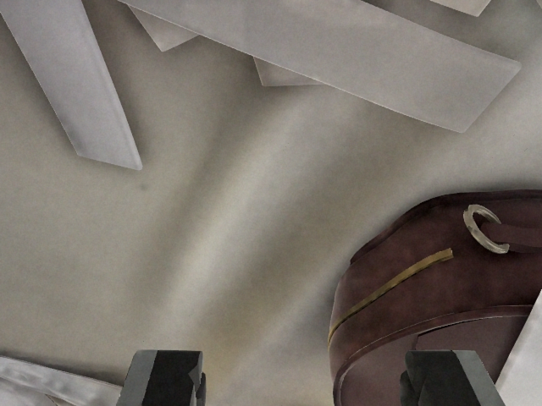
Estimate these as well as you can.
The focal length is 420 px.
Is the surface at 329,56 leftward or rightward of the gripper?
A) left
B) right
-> B)
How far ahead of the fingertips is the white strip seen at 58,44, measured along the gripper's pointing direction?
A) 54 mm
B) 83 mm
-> B)
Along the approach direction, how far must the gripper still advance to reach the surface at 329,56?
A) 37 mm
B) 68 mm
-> B)
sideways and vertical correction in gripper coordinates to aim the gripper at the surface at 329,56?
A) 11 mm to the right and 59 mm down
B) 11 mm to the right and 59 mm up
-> B)
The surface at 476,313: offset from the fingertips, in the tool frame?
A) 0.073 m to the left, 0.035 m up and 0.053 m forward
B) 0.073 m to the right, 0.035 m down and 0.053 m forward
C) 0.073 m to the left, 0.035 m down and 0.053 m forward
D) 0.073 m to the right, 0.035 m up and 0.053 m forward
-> B)
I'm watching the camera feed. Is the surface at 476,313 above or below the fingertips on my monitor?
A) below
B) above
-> B)
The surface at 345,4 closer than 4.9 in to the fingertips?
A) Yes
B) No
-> A)
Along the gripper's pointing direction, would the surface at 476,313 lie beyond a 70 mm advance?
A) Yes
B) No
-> B)
